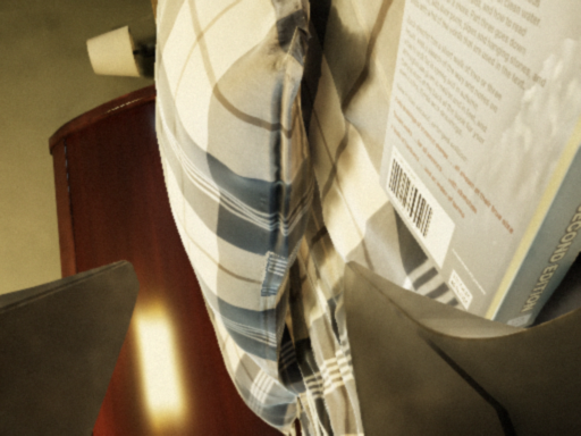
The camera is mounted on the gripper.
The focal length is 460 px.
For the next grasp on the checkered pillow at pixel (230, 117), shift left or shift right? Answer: Left
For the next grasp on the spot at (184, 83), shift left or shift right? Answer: Left
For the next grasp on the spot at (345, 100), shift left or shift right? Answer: Right
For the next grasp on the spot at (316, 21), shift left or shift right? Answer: Right
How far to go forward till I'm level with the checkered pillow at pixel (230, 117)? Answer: Approx. 0.23 m
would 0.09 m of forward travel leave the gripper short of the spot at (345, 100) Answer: Yes
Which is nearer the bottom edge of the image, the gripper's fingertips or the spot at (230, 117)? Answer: The gripper's fingertips
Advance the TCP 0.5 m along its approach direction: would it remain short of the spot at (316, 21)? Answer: No
